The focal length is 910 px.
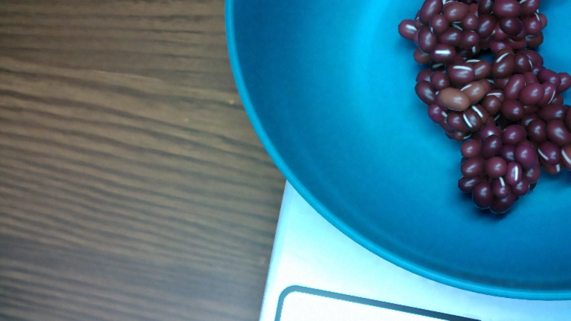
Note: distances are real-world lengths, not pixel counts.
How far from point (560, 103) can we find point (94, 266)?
18.3 cm

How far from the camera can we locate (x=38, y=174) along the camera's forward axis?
36.8 centimetres

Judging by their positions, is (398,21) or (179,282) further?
(179,282)

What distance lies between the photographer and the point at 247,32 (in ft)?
0.856

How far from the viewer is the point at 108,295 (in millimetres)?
349

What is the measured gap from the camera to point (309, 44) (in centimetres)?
30.4

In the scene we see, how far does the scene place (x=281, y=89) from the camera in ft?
0.913

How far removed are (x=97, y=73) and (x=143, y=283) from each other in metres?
0.090

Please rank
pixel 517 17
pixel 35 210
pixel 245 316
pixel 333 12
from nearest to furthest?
pixel 517 17
pixel 333 12
pixel 245 316
pixel 35 210

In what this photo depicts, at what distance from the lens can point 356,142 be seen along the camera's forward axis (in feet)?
0.991

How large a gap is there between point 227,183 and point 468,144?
0.360 feet

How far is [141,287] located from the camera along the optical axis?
34.8cm

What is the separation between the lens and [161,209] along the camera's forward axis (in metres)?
0.355

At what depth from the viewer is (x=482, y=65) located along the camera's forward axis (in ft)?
0.925

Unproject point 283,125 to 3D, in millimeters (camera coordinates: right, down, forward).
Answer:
(-1, -10, 263)

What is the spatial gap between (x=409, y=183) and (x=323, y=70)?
4.8cm

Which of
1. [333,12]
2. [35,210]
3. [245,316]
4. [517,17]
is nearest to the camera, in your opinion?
[517,17]

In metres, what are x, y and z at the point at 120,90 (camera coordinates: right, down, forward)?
(-0.067, -0.029, 0.372)

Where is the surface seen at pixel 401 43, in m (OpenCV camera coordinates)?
(0.040, -0.040, 0.311)

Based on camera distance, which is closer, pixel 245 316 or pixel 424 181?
pixel 424 181

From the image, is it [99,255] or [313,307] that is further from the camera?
[99,255]

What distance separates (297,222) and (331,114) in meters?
0.042

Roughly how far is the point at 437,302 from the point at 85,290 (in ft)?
0.447
